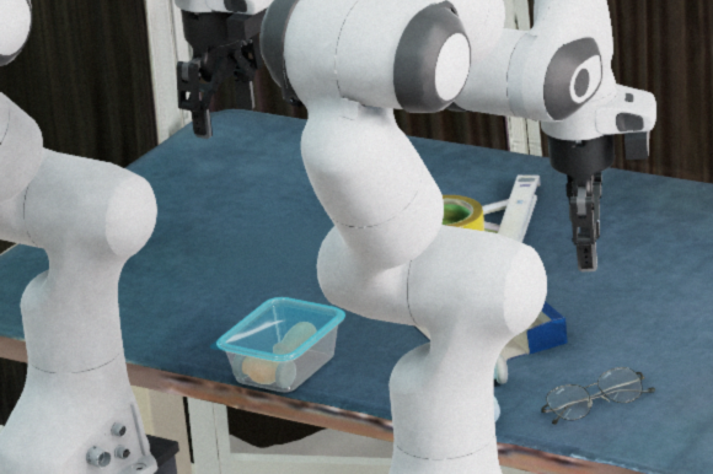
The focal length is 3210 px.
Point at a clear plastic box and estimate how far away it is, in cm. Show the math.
Location: (293, 373)
Edges: (236, 377), (334, 352)
Size in pixels = sqrt((334 - 236)^2 + (377 - 352)^2) = 101 px
Actual size ≈ 12.8 cm
Distance from the camera = focal length * actual size / size in pixels = 3210 * 12.8 / 101 = 406.8 cm
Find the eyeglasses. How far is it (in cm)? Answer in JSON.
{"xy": [573, 408], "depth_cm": 379.1}
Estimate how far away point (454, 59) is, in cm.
312.8
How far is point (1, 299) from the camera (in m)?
4.191
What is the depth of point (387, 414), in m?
3.833
